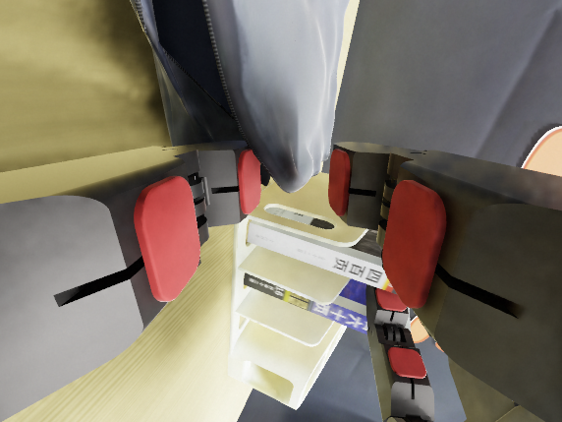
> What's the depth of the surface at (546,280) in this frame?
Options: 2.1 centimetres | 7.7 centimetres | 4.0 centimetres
4.0 centimetres
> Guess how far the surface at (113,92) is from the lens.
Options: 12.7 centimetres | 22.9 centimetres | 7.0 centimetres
12.7 centimetres
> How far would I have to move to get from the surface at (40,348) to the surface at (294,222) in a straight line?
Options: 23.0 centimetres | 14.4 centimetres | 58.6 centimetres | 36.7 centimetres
23.0 centimetres
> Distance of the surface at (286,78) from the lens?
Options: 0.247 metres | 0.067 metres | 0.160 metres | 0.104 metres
0.160 metres
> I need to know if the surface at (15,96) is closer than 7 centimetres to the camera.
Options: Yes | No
No
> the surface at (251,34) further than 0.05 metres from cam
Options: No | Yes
Yes
